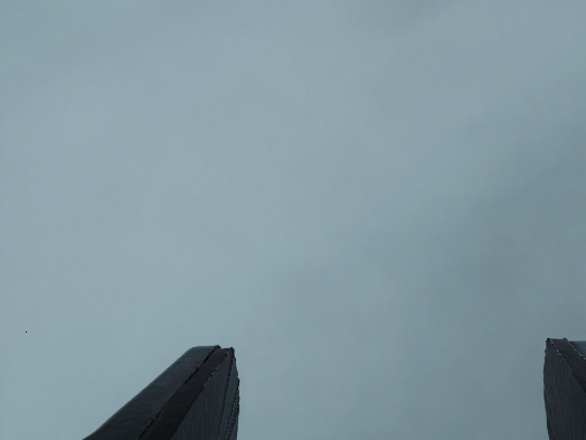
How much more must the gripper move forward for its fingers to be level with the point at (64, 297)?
78 mm
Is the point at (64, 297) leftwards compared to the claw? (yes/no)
yes
